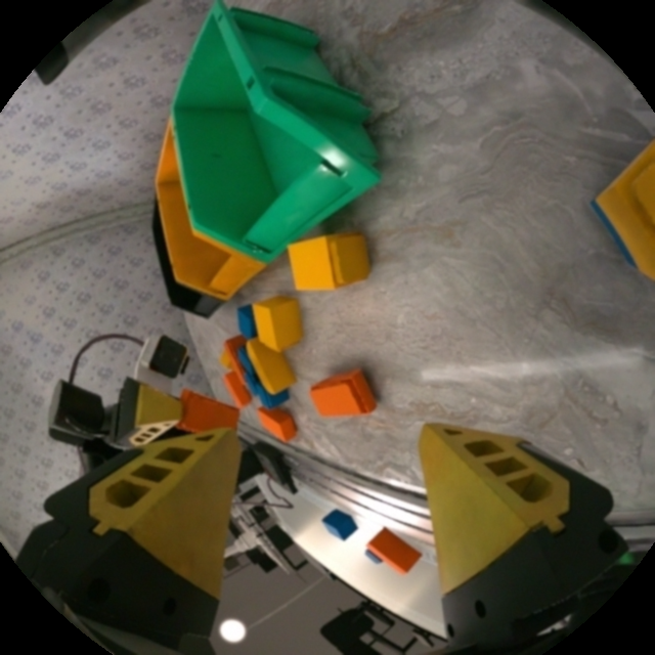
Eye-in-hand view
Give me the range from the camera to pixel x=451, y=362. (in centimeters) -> I'd say 14.8 centimeters.
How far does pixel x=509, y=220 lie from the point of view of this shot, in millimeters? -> That's 98 millimeters.
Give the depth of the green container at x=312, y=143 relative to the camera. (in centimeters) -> It's about 9.8 centimeters away.
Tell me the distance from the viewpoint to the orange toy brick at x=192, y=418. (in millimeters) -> Looks like 186 millimeters.
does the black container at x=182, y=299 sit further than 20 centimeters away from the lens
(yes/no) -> Yes.
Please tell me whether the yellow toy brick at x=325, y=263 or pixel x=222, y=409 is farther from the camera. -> I'd go with pixel x=222, y=409.
